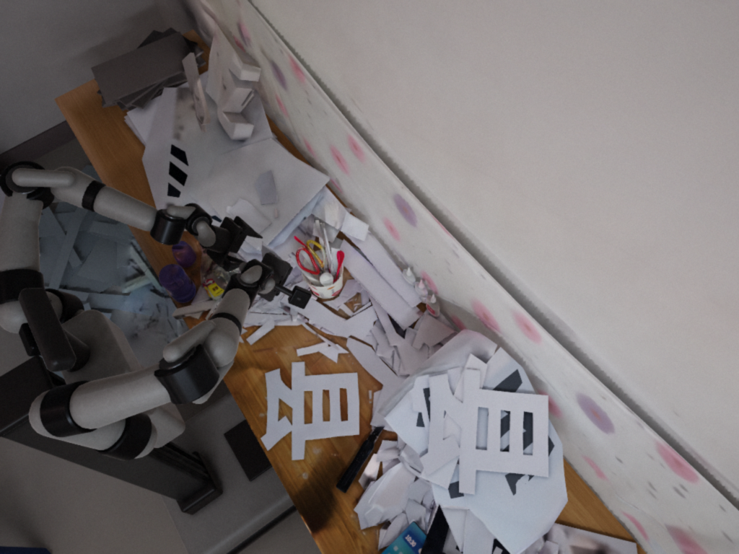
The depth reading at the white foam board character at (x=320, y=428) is 151 centimetres.
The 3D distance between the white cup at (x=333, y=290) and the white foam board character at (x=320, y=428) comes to 38 centimetres.
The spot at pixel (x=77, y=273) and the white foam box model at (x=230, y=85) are 136 centimetres apart.
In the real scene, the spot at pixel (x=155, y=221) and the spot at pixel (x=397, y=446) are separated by 79 centimetres, point to point.
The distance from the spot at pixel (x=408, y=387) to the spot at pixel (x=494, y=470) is 26 centimetres.
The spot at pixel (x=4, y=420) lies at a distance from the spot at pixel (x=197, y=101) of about 114 centimetres.
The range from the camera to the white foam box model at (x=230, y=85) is 187 centimetres.
